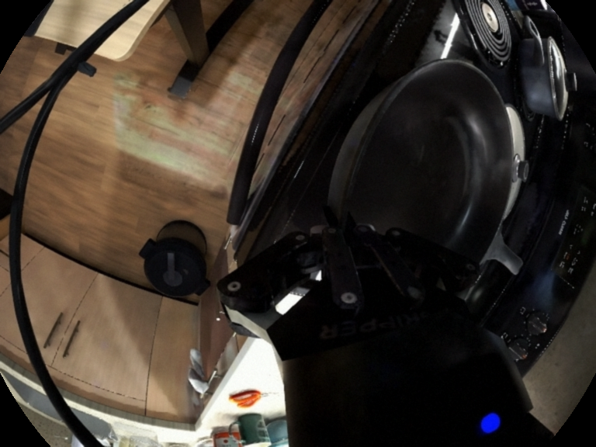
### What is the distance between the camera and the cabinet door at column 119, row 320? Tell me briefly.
Around 77.7 cm.

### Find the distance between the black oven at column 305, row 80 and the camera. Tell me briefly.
Maybe 29.2 cm.

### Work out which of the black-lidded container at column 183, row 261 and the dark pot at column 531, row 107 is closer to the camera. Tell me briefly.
Should be the dark pot.

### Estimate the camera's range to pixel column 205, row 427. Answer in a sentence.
That's 51.1 cm.

